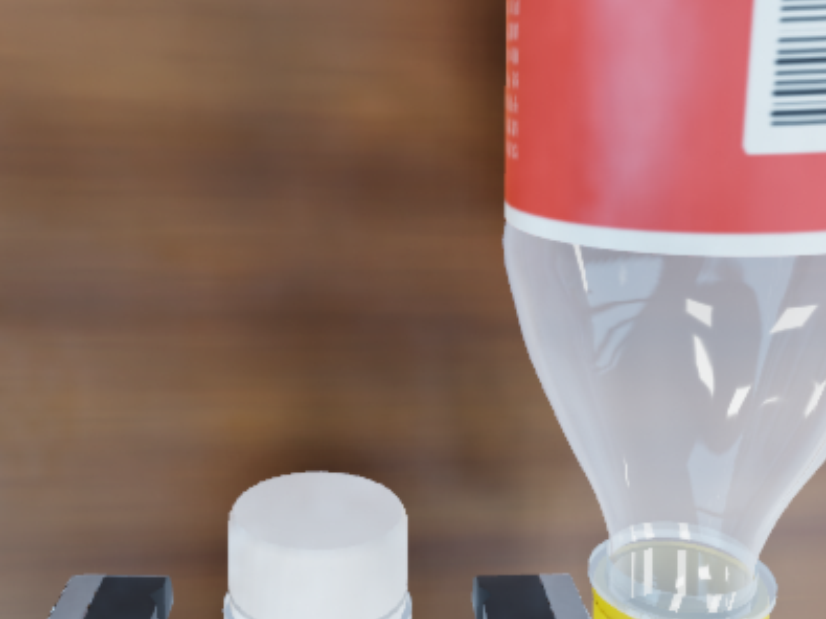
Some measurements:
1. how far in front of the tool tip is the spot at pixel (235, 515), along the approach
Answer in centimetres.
Approximately 1.2 centimetres.
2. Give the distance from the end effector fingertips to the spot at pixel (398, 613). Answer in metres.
Approximately 0.016 metres.
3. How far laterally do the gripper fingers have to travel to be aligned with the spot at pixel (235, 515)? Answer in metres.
Left by 0.015 metres.
